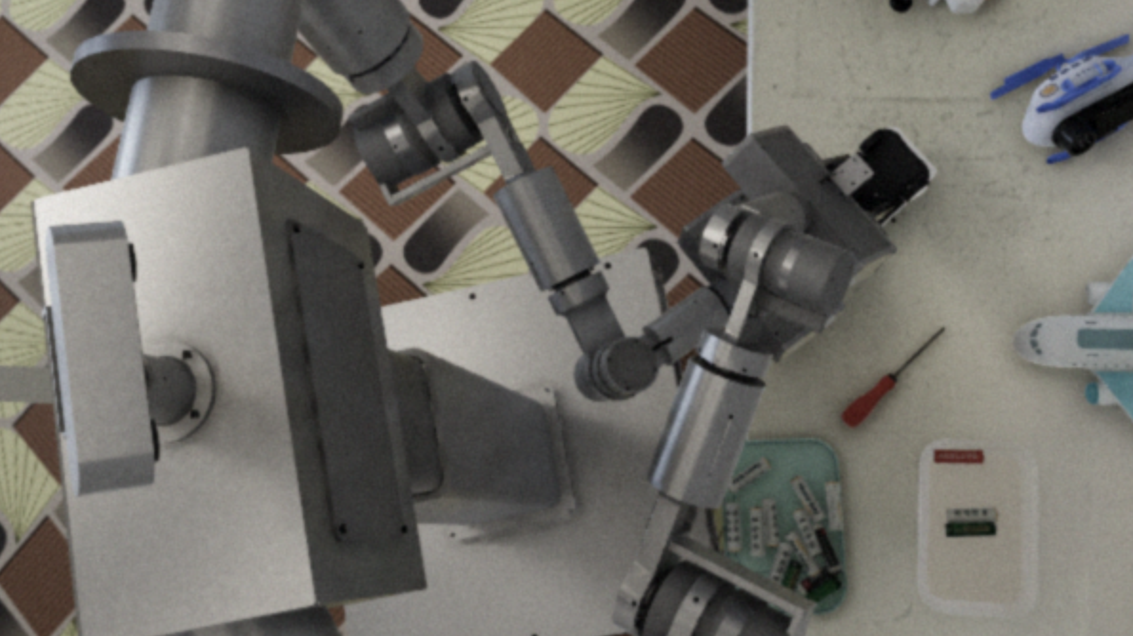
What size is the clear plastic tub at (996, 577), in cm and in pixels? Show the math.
True size ≈ 17.4 cm
Edge pixels: (978, 439), (978, 616)
Size in the image = 616 - 439 = 177 px
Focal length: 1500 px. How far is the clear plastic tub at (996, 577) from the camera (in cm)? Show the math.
Distance = focal length × true size / size in the image = 1500 × 17.4 / 177 = 147.5 cm
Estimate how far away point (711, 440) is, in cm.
126.0
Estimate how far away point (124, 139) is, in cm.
116.5
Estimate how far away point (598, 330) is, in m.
1.54
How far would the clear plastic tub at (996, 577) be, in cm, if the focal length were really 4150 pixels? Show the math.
Distance = focal length × true size / size in the image = 4150 × 17.4 / 177 = 408.0 cm
